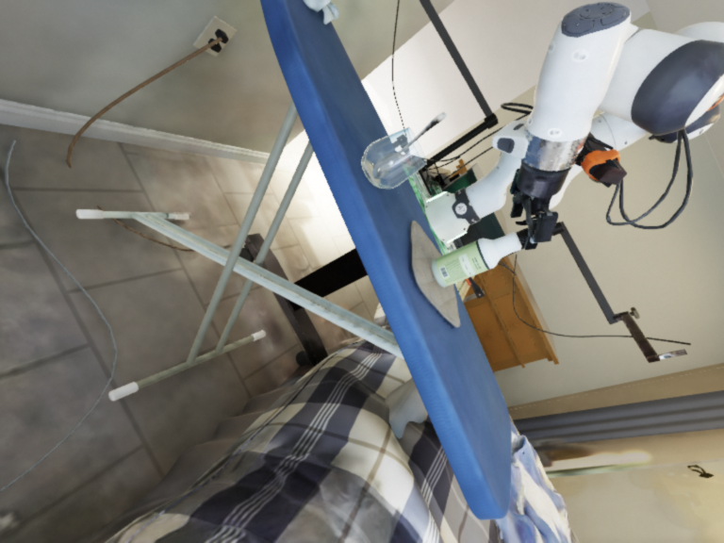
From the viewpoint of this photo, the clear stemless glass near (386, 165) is 510 millimetres away.
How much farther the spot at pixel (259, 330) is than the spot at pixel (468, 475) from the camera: 855 millimetres.
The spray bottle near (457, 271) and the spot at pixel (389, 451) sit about 395 millimetres from each other.
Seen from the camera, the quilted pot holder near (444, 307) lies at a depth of 597 millimetres.
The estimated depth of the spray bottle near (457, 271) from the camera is 593 millimetres.
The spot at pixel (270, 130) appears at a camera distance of 1517 millimetres.
